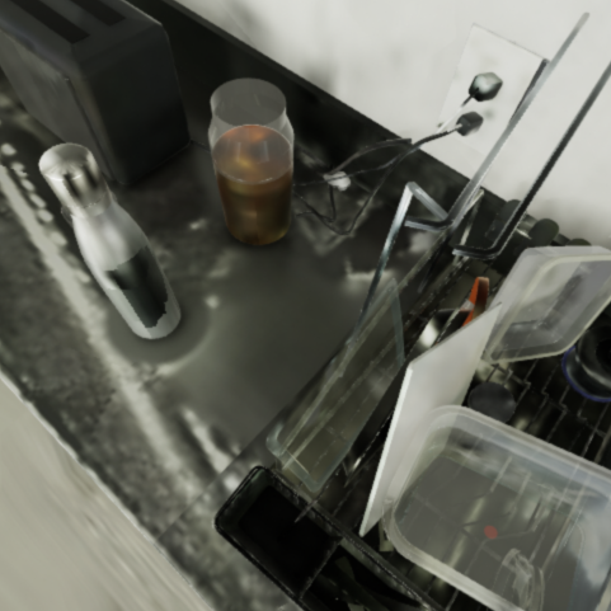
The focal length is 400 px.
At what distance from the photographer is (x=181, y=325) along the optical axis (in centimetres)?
56.2

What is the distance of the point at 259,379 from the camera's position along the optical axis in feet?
1.717

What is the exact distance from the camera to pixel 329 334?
565mm

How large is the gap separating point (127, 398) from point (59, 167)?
0.917 ft

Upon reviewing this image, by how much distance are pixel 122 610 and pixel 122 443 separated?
947mm

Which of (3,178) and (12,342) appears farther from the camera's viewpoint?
(3,178)

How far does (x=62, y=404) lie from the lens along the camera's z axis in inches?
19.35

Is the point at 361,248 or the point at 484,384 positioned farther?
the point at 361,248

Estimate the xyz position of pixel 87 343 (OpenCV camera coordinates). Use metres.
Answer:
(-0.297, 0.058, 0.540)

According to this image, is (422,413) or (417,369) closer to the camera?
(417,369)

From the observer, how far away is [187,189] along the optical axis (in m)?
0.701

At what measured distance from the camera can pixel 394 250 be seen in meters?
0.653

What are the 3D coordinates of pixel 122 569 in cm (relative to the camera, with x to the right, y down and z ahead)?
(-54.7, 79.6, 107.2)

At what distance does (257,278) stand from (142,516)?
0.355 m

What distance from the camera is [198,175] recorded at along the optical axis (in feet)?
2.361

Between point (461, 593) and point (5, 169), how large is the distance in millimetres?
908

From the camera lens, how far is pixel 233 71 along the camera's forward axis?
77.3cm
